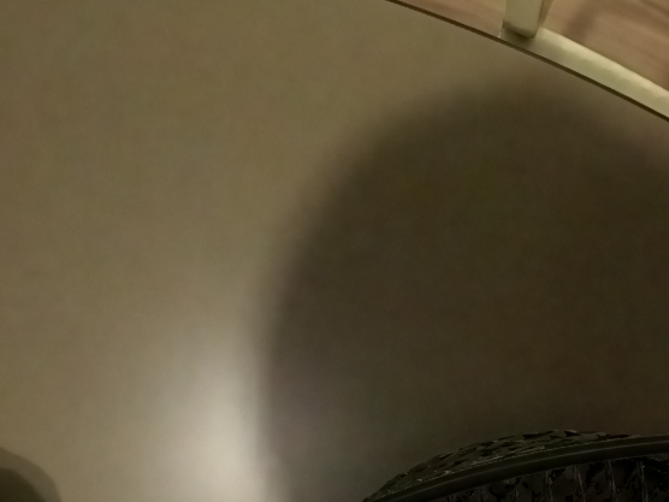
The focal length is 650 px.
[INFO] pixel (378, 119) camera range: 16.8 centimeters.
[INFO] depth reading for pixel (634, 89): 43.8 centimeters.
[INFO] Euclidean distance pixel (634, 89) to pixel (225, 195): 37.8 centimeters.
